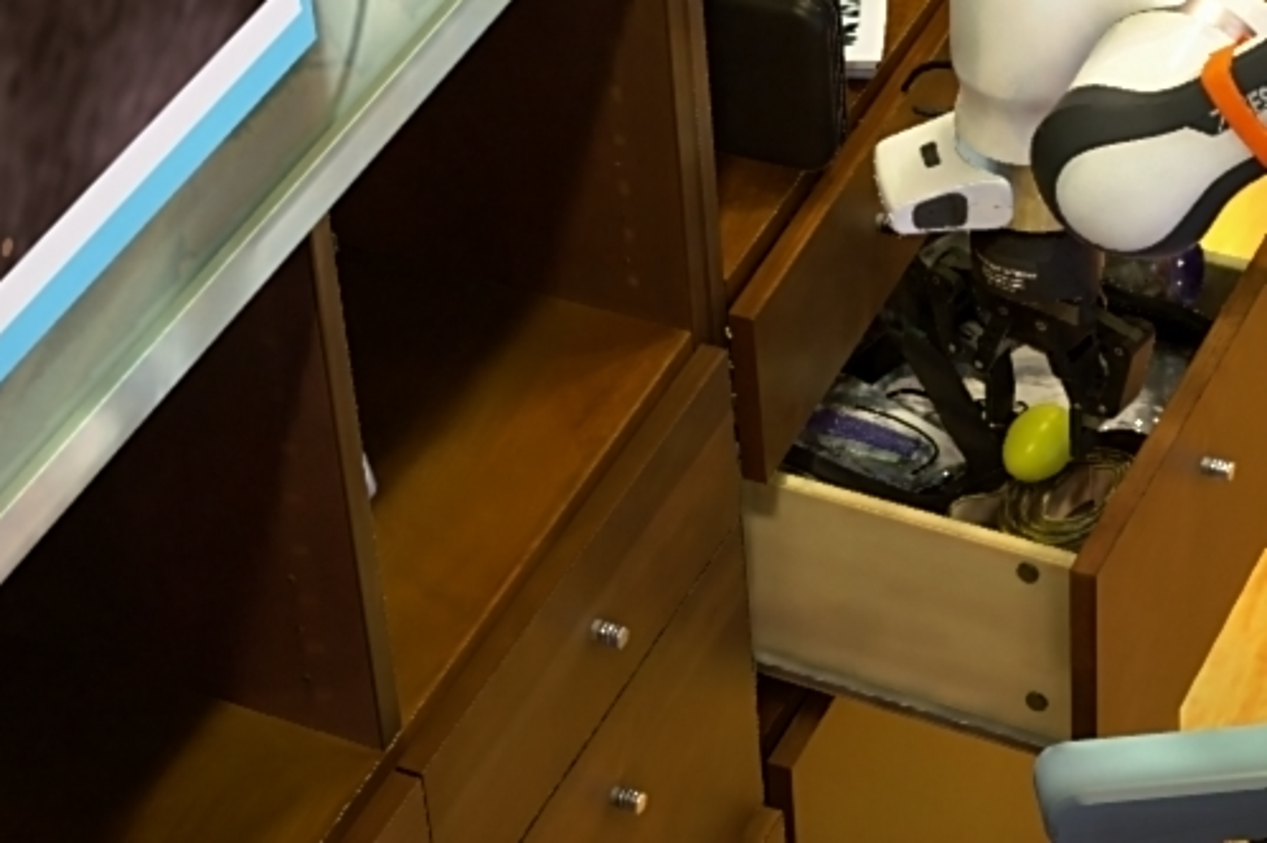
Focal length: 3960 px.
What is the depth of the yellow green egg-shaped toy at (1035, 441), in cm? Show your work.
True size ≈ 4.3 cm
Edges: (1034, 406), (1038, 479)
Apparent size = √((1038 - 1034)² + (479 - 406)²) = 73 px
Depth = focal length × true size / apparent size = 3960 × 4.3 / 73 = 233.3 cm
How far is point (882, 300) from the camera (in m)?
2.365
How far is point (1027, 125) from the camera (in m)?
2.123
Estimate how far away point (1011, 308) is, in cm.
223.2
